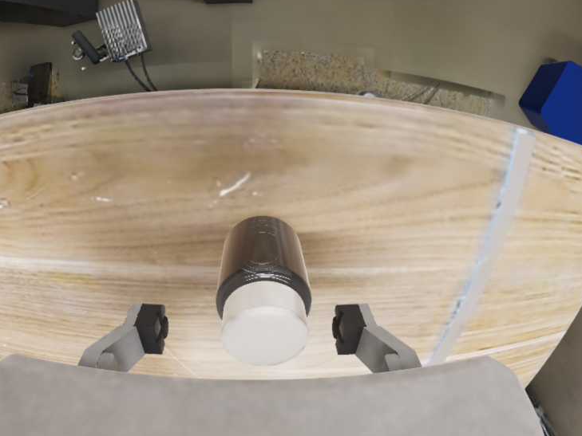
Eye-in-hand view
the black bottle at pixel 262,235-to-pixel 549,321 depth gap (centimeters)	11.6
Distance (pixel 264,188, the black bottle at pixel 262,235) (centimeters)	3.2
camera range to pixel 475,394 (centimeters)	8.6
